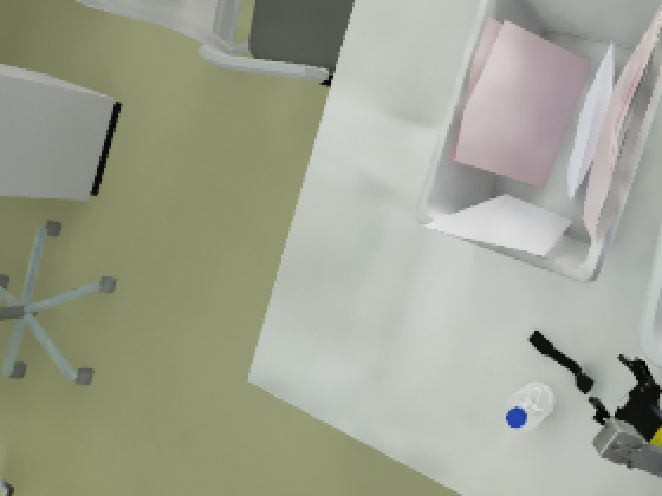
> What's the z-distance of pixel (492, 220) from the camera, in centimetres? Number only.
94.8
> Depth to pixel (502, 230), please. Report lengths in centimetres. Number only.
90.3
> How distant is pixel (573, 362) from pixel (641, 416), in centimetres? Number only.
25.8
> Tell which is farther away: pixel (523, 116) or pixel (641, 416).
pixel (523, 116)
